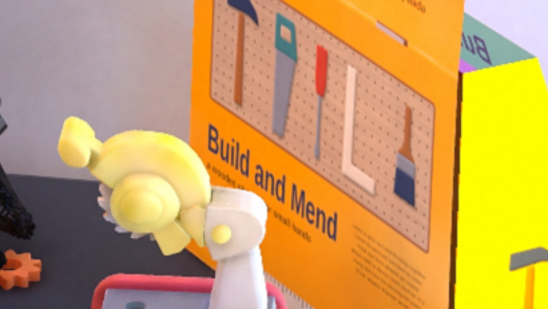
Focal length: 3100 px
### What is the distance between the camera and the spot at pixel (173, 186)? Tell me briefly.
2.15 metres.

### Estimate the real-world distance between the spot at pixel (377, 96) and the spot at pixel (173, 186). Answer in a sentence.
It's about 0.24 metres.

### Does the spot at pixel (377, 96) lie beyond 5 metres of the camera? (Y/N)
N.

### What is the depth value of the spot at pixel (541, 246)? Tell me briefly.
About 2.33 metres from the camera.

